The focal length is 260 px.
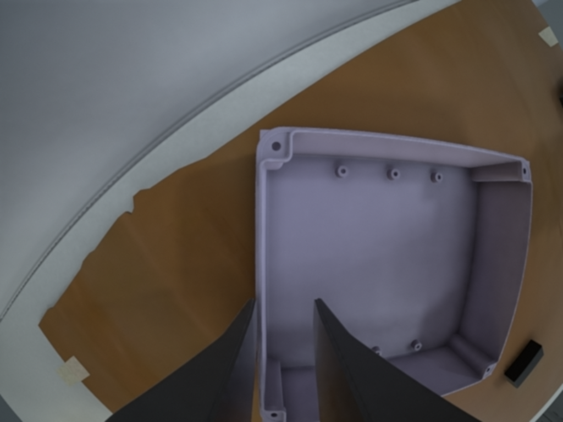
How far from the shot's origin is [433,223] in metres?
0.150

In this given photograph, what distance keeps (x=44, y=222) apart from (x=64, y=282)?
6.4cm

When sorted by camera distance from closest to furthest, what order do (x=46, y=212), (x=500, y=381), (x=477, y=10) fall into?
(x=46, y=212), (x=477, y=10), (x=500, y=381)

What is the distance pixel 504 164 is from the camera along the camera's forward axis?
11.5cm

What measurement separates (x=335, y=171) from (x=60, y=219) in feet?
0.575

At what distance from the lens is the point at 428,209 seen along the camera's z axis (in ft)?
0.489

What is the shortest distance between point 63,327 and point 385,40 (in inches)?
12.72

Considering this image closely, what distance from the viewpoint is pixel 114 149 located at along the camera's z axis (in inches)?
4.57

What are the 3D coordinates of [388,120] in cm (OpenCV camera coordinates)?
(6.6, -5.6, 14.7)

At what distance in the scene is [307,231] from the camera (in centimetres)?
14.6

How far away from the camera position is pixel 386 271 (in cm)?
15.1

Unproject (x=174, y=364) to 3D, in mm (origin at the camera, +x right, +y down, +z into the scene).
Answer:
(-75, 107, 152)

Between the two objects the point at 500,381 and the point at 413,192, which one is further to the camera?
the point at 500,381

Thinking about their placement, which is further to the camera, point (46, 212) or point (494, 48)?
point (494, 48)

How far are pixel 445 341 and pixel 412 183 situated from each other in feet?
0.418

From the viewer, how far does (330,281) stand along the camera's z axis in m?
0.149

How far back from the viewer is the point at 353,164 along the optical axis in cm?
14.5
